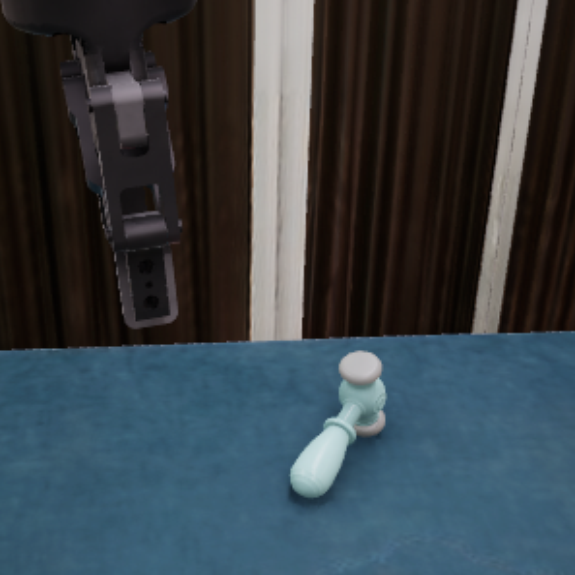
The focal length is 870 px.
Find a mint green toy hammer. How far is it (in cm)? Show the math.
Pixel: (357, 399)
Edge pixels: (314, 497), (378, 358)
Span in the image = √((378 - 314)² + (497 - 358)²) = 153 px
True span ≈ 12.2 cm
Depth = focal length · true span / span in the image = 870 · 12.2 / 153 = 69.4 cm
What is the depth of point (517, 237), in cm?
145.2
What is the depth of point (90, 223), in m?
1.19
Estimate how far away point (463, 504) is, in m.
0.66
